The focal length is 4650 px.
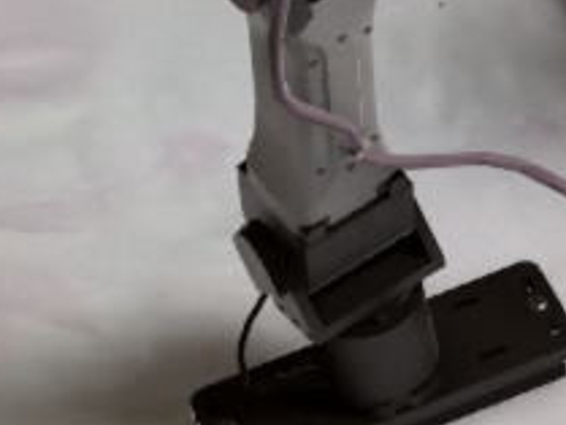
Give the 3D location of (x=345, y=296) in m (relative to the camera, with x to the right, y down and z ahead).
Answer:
(0.032, 0.043, 2.378)

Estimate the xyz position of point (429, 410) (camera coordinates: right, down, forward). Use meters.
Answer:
(0.076, 0.103, 2.418)

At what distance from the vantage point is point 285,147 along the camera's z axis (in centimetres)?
229.0

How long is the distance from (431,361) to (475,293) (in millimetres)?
63

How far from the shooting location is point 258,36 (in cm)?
223.3

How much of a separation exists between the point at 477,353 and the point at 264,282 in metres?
0.14

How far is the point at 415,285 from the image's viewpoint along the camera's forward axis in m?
2.39

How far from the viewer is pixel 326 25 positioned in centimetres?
219.0

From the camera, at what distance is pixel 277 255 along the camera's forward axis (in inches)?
92.58

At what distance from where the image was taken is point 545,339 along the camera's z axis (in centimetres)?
243.0

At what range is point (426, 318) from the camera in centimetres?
239.9

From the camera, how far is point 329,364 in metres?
2.40

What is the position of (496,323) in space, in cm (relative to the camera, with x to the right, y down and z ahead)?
(11.2, 5.8, 244.4)

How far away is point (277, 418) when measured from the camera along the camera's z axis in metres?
2.43

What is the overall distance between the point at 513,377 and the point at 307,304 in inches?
5.16

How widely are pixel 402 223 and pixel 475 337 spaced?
104 millimetres
